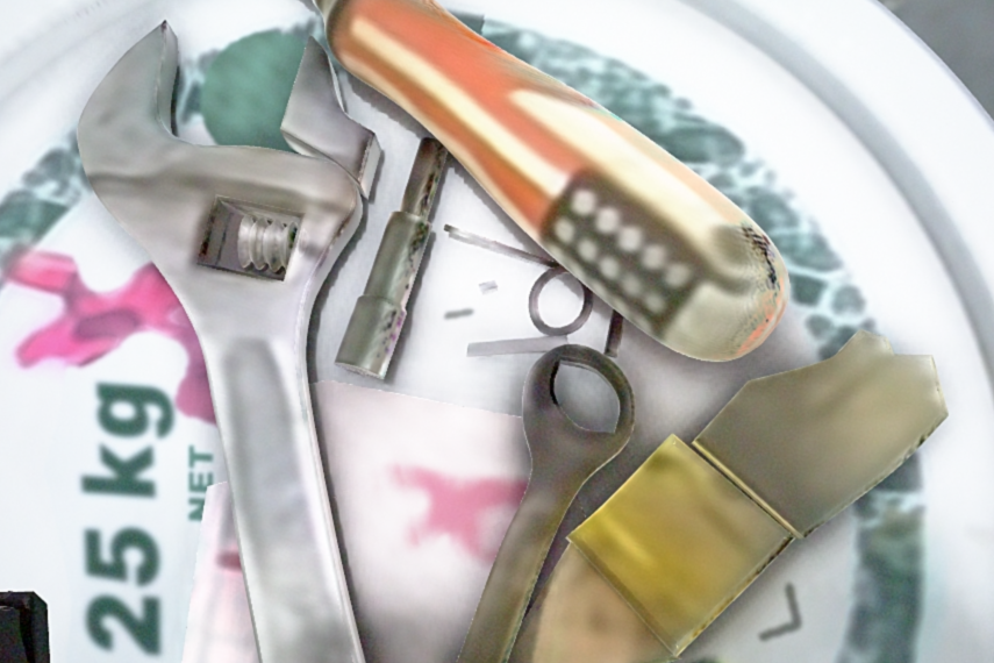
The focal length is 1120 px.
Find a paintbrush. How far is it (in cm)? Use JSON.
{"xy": [850, 421], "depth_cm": 23.4}
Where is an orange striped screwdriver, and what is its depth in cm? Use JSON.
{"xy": [591, 212], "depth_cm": 22.2}
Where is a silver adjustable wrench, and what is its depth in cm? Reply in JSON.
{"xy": [219, 252], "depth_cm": 25.4}
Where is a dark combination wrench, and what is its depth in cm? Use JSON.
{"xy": [565, 471], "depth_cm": 23.6}
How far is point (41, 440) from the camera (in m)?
0.250
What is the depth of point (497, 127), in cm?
22.9
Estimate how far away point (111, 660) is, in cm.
23.9
